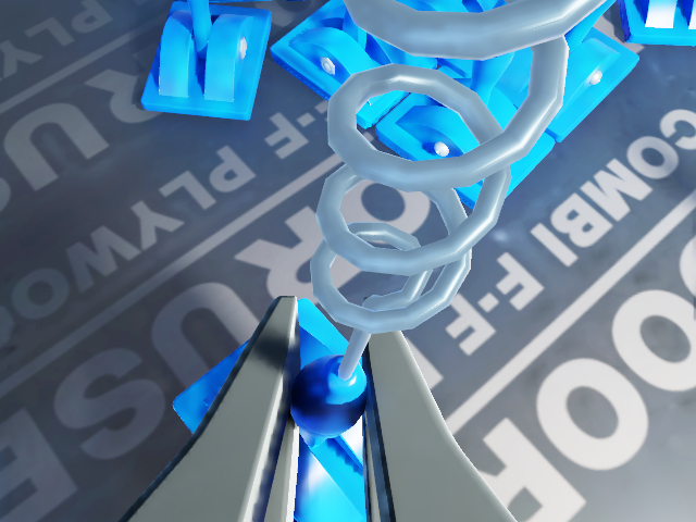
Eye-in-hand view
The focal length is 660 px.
[request] Determine the additional camera distance of point (213, 78) over point (225, 404). I need it in mm.
[reply] The gap is 131 mm.
[request] What's the distance from my viewpoint to the blue stand at (335, 394)? I need it in mm.
[reply] It's 71 mm away.
[request] Estimate how far the blue stand at (335, 394) lies from point (225, 404) in the physical scene. I need it in mm.
[reply] Somewhere around 12 mm.
[request] how far is it point (158, 47) to point (673, 21)
I need it in mm.
[reply] The distance is about 171 mm.
[request] Need the camera-distance difference: point (158, 47) minus point (296, 336). I need it in mm.
[reply] Point (158, 47) is 118 mm farther back.
[request] Is point (673, 21) nearer than 100 mm to the camera or not? Answer yes or no.
[reply] no
